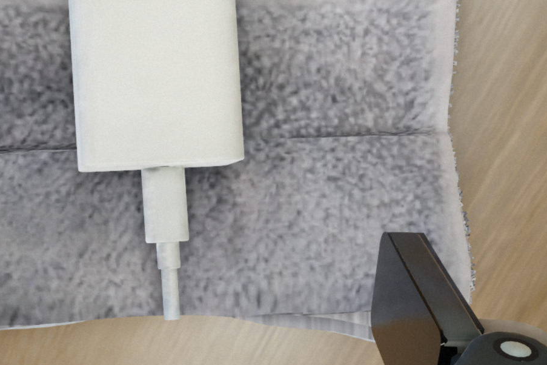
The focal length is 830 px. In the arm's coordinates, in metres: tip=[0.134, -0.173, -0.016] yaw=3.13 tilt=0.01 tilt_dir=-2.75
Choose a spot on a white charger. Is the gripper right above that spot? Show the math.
White charger: at (160, 61)
Going straight down, the gripper lands at: (176, 186)
Error right in the image ≈ -0.003 m
Error up in the image ≈ 0.029 m
Image right, in the arm's axes = (cos(yaw), sin(yaw)) = (cos(3.13), sin(3.13)) = (-1.000, 0.012)
Image up, in the arm's axes = (-sin(yaw), cos(yaw)) = (-0.012, -1.000)
Move = error right * image right + error up * image up = -0.003 * (-1.000, 0.012) + 0.029 * (-0.012, -1.000) = (0.003, -0.029) m
Goal = tip + move = (0.134, -0.173) + (0.003, -0.029) = (0.137, -0.202) m
Distance to move = sqrt(0.003^2 + (-0.029)^2) = 0.029 m
Lined up (within 0.02 m)? 0.029 >= 0.02, so no
